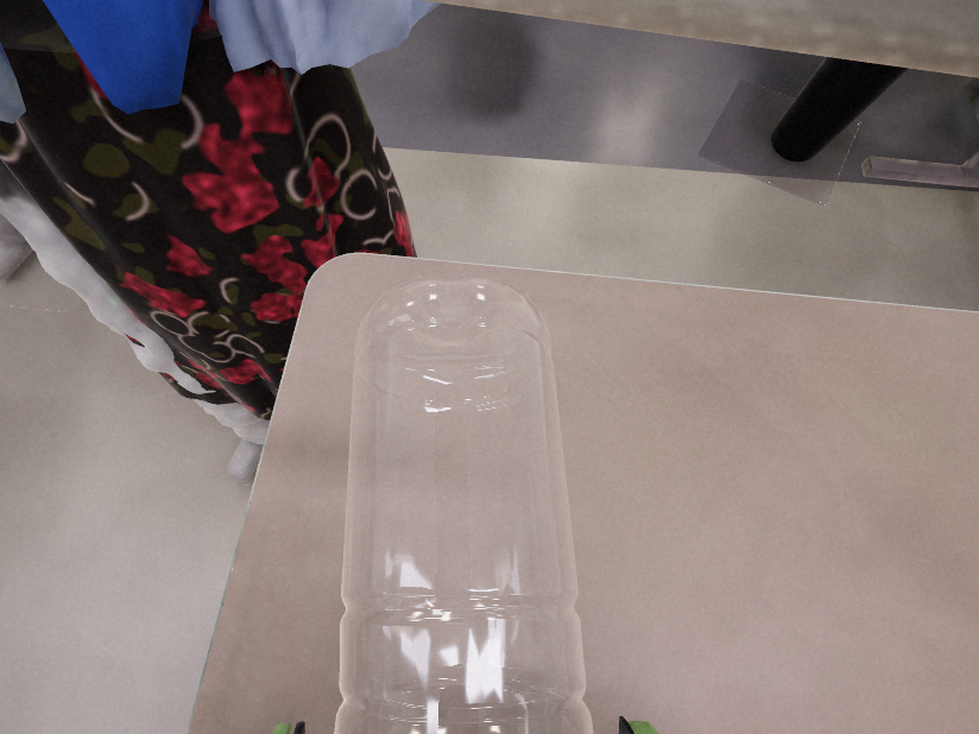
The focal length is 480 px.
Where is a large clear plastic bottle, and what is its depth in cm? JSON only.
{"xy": [421, 725], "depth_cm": 10.9}
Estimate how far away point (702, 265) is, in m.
1.283
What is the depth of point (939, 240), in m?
1.306
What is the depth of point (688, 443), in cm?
20.4
